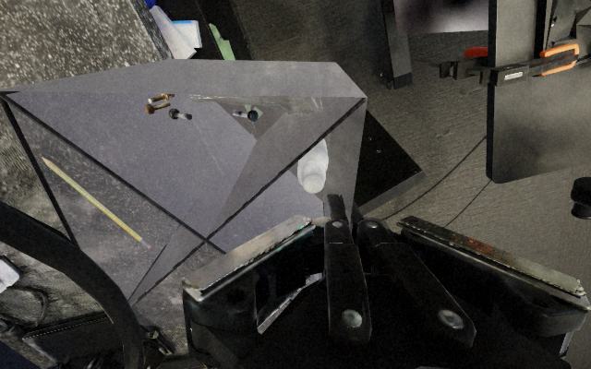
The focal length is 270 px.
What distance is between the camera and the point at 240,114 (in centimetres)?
11.7

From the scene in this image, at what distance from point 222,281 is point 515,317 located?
0.09 meters

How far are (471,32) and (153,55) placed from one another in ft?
3.93

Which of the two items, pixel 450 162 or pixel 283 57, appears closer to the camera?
pixel 283 57

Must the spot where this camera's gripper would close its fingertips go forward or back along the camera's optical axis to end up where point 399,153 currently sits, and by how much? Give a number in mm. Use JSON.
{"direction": "forward", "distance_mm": 306}

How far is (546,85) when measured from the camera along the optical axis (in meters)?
0.35

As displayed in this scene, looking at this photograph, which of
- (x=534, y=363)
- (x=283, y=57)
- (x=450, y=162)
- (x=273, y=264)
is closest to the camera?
(x=534, y=363)

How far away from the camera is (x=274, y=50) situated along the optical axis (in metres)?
1.06

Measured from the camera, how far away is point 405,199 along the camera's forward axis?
1.40 meters

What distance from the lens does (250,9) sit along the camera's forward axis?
998 mm

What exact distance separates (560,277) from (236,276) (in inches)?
4.10

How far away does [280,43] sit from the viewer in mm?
1052

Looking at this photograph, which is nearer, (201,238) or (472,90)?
(201,238)

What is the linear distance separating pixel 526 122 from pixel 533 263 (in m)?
0.39

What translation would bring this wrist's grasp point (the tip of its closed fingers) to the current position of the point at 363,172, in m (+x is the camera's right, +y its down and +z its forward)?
(0.103, -0.039, 0.339)

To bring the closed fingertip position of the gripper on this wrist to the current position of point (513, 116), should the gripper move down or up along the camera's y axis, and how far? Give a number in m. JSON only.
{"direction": "up", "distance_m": 0.109}

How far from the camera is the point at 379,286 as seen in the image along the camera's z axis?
9.0 cm

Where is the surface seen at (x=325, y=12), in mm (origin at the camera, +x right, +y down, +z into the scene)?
(113, -646, 1001)

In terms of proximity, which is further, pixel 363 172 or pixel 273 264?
pixel 363 172

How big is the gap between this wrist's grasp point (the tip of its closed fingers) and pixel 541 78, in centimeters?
37.2

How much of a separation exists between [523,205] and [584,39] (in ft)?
4.67

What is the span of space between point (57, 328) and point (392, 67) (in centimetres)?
119.9

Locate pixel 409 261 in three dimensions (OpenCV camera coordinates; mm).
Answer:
(39, 26, 92)

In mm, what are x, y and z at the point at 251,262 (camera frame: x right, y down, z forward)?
(-15, 28, 94)

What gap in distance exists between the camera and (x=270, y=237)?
0.343 ft

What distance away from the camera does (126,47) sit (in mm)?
293

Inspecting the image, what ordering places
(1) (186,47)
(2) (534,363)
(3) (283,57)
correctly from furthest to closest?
(3) (283,57), (1) (186,47), (2) (534,363)
